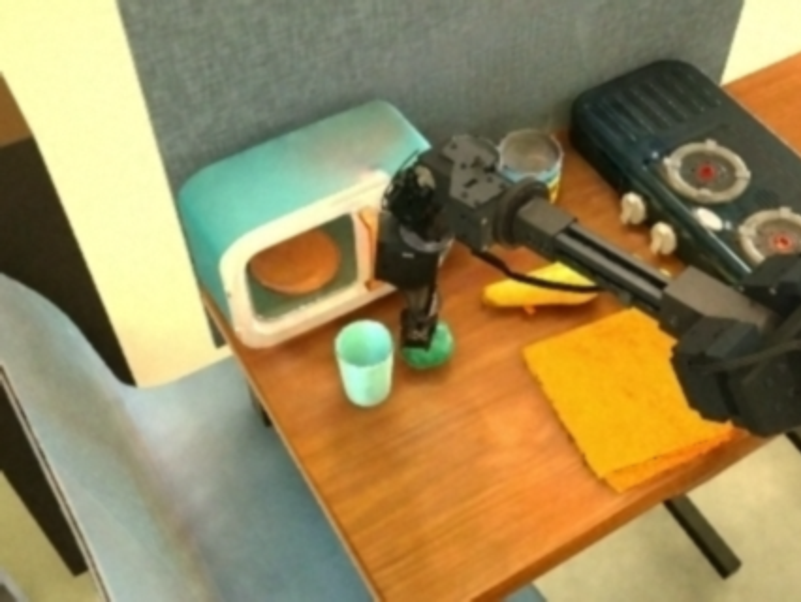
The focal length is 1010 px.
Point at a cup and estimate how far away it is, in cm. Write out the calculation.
Location: (354, 352)
Opposite edges: (363, 319), (363, 405)
Apparent size = 405 - 319 = 86 px
Actual size: about 7.8 cm
Depth = focal length * actual size / apparent size = 1010 * 7.8 / 86 = 91.6 cm
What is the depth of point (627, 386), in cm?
91.2
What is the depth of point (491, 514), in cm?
83.6
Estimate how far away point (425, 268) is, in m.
0.766
